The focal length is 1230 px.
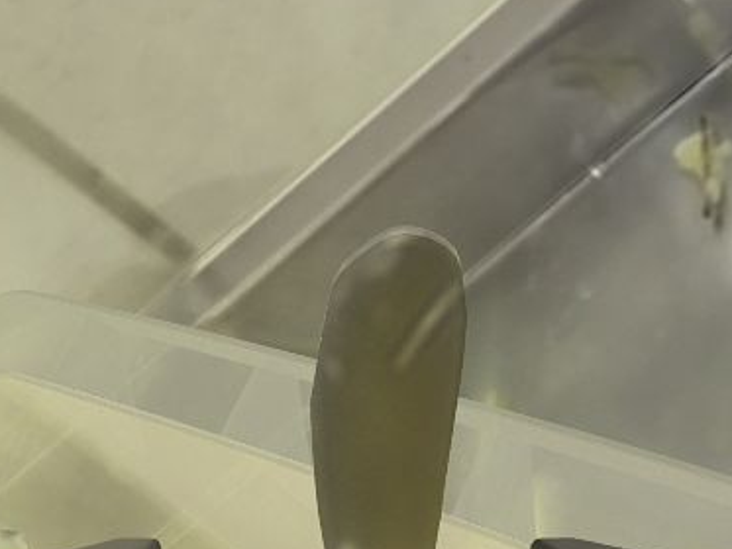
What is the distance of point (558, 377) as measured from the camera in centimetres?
36.9

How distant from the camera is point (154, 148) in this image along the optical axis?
35.0 centimetres

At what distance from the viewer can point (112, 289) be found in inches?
14.85

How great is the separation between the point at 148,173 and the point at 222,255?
0.040m

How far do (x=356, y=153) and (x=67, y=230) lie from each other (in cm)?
9.0

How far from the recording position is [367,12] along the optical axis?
13.91 inches

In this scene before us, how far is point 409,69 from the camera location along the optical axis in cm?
37.4

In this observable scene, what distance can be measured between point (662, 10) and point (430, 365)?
257mm

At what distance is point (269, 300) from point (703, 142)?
0.142 m

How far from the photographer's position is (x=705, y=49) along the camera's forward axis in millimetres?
388

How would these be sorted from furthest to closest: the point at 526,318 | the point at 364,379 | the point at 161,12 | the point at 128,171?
the point at 526,318, the point at 128,171, the point at 161,12, the point at 364,379

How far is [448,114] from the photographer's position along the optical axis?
36.5cm

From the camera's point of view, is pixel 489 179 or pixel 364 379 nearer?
pixel 364 379

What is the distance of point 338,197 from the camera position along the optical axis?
369 mm

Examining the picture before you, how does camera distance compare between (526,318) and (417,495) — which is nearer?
(417,495)

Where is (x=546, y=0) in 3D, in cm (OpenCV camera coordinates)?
(5.3, -8.1, 36.2)

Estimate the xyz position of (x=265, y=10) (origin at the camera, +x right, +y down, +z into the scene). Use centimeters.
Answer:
(-2.8, -7.3, 33.8)

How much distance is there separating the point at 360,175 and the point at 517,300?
0.065 m

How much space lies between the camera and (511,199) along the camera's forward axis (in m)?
0.393

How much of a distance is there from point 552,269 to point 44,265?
0.512ft

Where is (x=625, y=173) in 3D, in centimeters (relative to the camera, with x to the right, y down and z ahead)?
(8.1, -3.2, 39.0)

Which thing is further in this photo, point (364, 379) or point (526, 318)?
point (526, 318)

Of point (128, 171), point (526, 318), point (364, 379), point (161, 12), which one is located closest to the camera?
point (364, 379)
